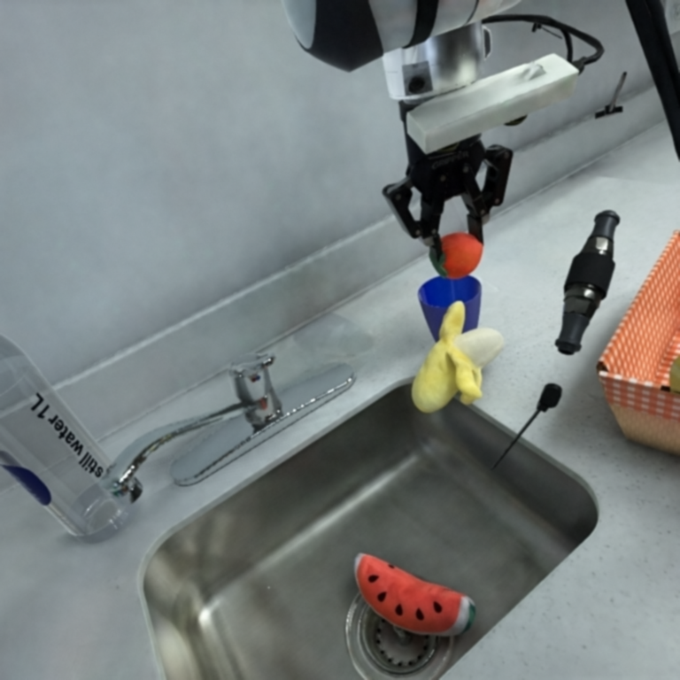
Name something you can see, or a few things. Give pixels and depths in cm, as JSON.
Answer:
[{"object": "tap lever", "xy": [246, 371], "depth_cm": 49.9}, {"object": "red fruit toy", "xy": [462, 255], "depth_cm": 51.7}, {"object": "banana", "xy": [445, 371], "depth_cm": 51.7}, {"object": "faucet", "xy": [197, 457], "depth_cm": 54.1}, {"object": "watermelon slice toy", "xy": [439, 606], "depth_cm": 46.3}]

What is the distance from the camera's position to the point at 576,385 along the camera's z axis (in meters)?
0.505

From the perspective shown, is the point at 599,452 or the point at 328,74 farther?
the point at 328,74

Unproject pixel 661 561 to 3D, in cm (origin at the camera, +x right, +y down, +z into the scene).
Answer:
(24.2, 16.7, 35.0)

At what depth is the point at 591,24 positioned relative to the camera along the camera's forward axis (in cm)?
83.8

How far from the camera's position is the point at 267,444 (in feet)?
1.798

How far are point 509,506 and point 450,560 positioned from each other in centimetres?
9.7

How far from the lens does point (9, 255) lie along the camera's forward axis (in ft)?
1.679

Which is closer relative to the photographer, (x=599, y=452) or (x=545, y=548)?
(x=599, y=452)

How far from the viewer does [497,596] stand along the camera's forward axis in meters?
0.498

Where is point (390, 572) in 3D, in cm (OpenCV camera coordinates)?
(5.4, 25.0, 50.1)

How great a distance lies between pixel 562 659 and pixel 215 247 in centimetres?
56.5

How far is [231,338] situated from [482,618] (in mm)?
468

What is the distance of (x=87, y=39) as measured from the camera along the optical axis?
47.5 centimetres

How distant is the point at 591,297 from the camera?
0.651ft

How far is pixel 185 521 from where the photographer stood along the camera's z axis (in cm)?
49.3

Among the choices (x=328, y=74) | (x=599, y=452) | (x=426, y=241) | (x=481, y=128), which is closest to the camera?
(x=481, y=128)

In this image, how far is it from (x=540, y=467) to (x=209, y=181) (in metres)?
0.514
